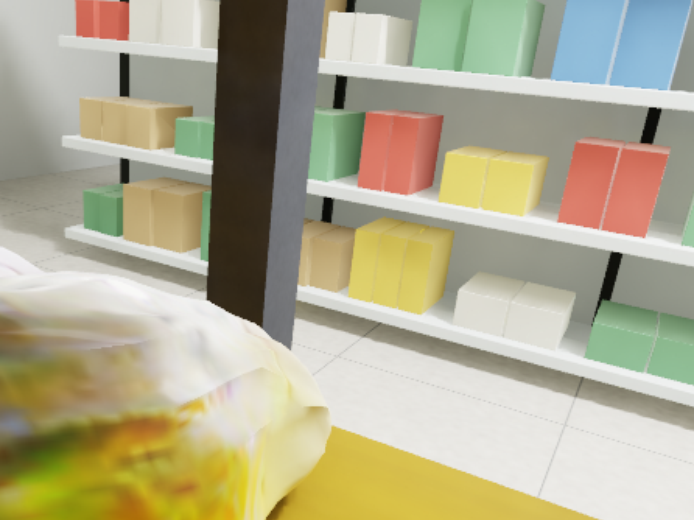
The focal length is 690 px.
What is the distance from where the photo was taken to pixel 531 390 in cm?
183.4

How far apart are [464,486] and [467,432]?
1442mm

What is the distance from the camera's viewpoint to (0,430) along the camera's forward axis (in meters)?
0.09

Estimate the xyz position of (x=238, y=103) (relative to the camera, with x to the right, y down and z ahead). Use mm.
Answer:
(-62, -85, 383)

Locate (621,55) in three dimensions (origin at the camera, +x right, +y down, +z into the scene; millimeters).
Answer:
(606, -452, 1662)

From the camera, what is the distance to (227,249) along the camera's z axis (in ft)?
1.34

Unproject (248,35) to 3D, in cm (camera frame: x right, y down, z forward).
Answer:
(-5.5, -11.8, 37.2)

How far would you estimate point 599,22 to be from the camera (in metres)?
1.65

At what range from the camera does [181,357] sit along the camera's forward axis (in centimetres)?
11.2

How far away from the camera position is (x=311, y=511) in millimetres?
172

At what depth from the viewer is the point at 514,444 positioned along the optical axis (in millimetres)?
1549

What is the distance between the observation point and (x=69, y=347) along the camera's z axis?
3.81 inches

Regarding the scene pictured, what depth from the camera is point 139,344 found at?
0.340 feet

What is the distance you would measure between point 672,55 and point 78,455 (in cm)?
176.0

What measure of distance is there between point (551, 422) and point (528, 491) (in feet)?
1.07
